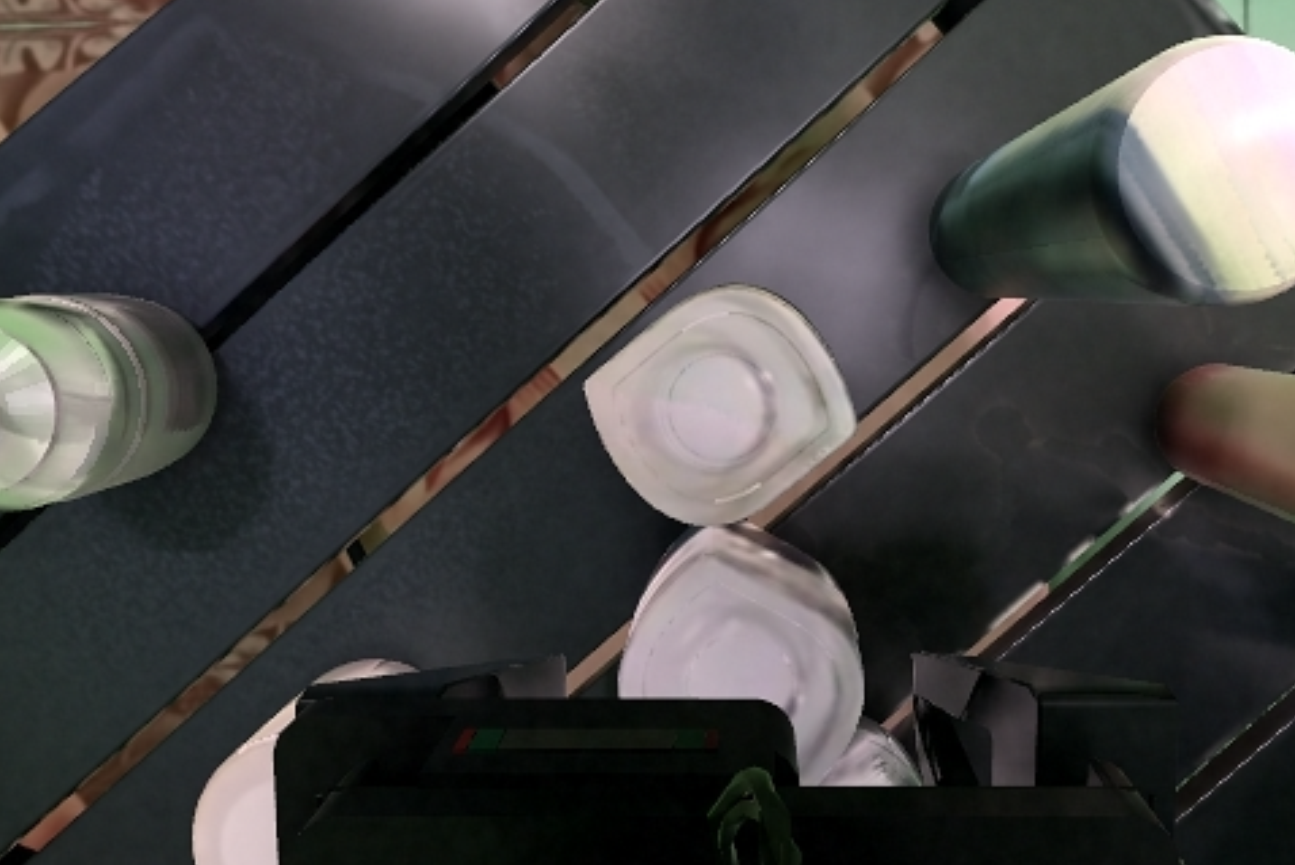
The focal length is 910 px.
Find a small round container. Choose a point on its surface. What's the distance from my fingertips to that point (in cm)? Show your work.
Where the fingertips would meet: at (742, 690), depth ≈ 20.5 cm
Small round container: at (136, 391), depth ≈ 19.9 cm
Ahead = object depth - fingertip depth = 19.9 - 20.5 = -0.6 cm
Right of the fingertips ≈ -13.3 cm
Down from the fingertips ≈ -6.7 cm
Distance = √(ahead² + right² + down²) = √((-0.6)² + (-13.3)² + (-6.7)²) = 14.9 cm
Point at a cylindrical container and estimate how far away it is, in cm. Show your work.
Location: (1236, 155)
Edges: (1145, 63), (1145, 303)
Size in the image = 303 - 63 = 240 px
True size ≈ 3.1 cm
Distance = focal length × true size / size in the image = 910 × 3.1 / 240 = 11.8 cm
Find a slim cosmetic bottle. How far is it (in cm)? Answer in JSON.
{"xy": [1242, 437], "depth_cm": 18.7}
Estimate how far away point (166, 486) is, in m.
0.235
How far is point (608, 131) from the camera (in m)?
0.229
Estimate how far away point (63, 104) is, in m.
0.230
